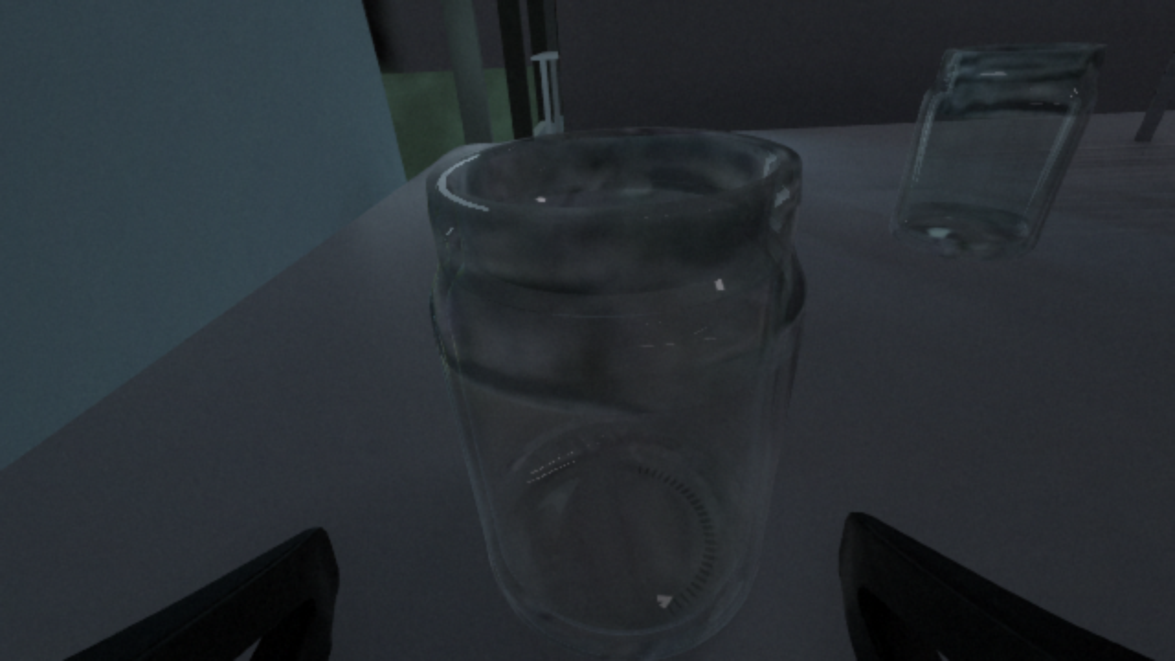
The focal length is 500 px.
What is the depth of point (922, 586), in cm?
6.9
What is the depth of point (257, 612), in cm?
7.4
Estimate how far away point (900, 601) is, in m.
0.074
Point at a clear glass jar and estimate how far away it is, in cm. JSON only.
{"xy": [619, 412], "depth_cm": 7.7}
